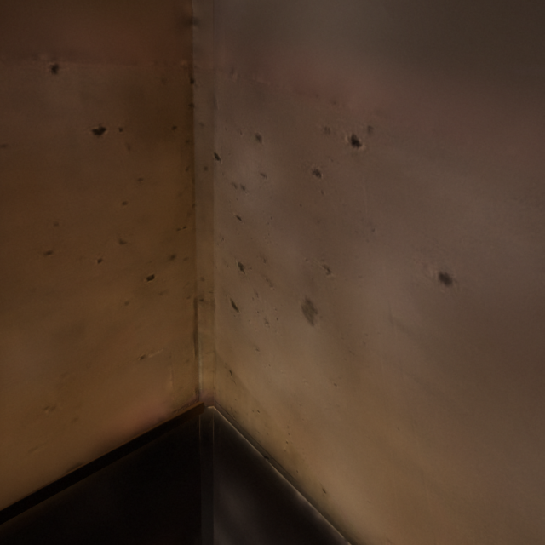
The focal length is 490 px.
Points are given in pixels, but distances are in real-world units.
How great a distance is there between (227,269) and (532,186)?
17.66 inches

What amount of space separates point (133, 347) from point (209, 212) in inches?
9.23

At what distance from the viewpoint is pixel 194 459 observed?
0.971 metres

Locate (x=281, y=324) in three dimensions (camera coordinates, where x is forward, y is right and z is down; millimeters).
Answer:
(666, 12, 69)

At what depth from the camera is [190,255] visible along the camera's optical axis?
0.743 m

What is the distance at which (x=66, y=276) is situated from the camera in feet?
2.039

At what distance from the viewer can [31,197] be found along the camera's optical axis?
552 mm

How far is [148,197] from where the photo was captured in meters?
0.652

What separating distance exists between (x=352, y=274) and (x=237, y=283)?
0.231m

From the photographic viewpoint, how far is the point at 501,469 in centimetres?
46.4

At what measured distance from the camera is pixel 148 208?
25.94 inches

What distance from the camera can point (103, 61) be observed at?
0.542 meters

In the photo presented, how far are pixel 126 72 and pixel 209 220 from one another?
0.230 m

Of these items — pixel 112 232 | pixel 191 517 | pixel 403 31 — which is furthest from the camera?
pixel 191 517

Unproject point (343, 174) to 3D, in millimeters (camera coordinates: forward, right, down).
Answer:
(505, 73, -100)

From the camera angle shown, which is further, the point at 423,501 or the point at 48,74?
the point at 423,501

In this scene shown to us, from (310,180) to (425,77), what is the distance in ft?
0.560

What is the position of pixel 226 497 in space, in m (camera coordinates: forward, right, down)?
(0.990, -0.093, 0.451)

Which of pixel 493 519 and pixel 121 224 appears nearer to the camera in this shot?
pixel 493 519

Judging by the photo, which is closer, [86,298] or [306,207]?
[306,207]

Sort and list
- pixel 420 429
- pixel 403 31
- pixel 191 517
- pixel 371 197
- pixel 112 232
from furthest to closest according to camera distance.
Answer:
pixel 191 517, pixel 112 232, pixel 420 429, pixel 371 197, pixel 403 31

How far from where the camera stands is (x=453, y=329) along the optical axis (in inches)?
18.06

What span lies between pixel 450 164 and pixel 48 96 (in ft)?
1.346
